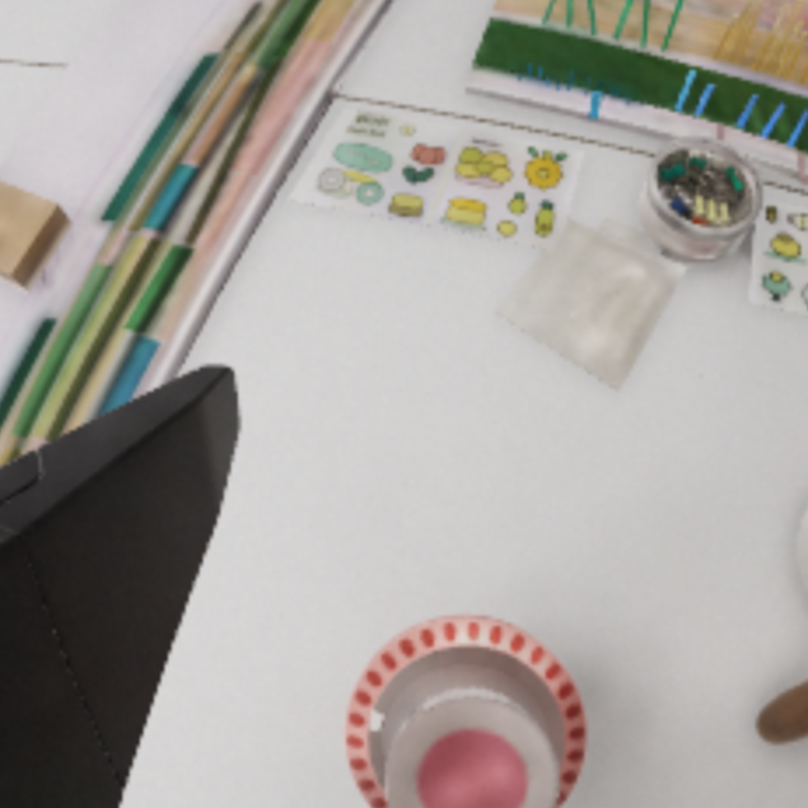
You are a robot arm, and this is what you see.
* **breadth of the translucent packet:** 7 centimeters
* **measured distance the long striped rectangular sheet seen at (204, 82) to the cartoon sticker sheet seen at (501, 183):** 19 centimeters
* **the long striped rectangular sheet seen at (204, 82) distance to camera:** 44 centimeters
